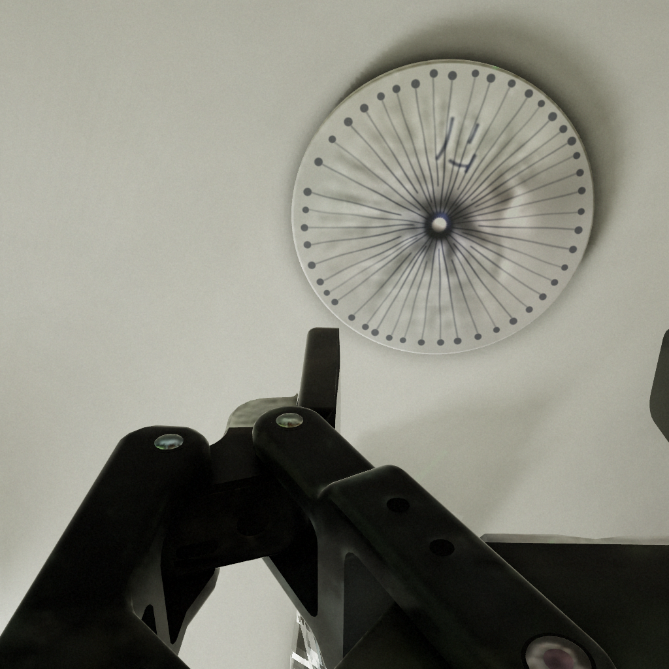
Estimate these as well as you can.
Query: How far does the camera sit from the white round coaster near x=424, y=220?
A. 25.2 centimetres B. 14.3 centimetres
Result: A
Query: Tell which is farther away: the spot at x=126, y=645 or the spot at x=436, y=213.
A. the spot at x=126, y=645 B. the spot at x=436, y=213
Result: B
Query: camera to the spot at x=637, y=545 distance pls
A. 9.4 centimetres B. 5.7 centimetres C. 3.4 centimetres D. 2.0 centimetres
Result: A
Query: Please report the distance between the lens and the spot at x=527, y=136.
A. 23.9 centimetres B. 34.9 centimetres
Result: A
